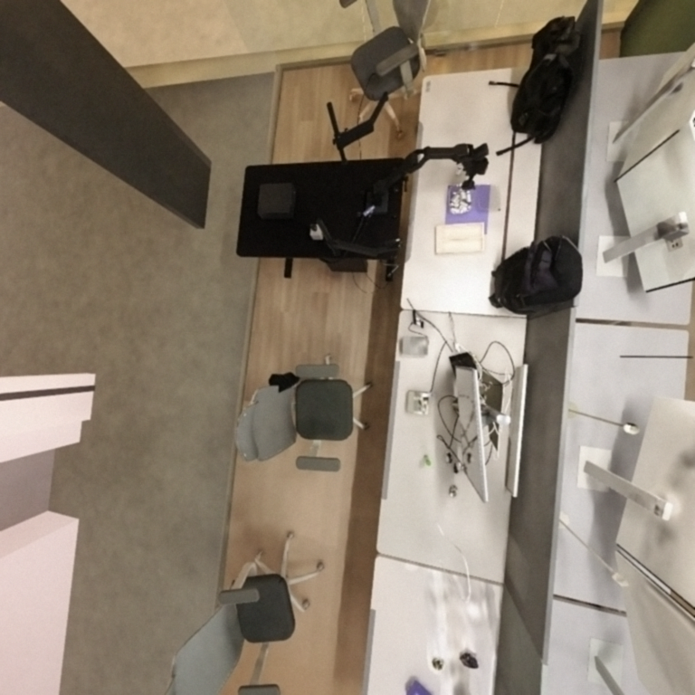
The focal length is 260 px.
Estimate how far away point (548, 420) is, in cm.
128.9
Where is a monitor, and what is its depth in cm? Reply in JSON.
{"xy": [476, 421], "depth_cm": 121.4}
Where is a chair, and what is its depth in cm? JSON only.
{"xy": [395, 71], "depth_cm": 210.8}
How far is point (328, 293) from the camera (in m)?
2.591
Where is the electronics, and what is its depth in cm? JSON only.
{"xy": [421, 400], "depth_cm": 165.5}
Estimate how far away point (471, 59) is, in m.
2.433
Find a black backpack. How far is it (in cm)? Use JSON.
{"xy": [531, 107], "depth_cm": 145.7}
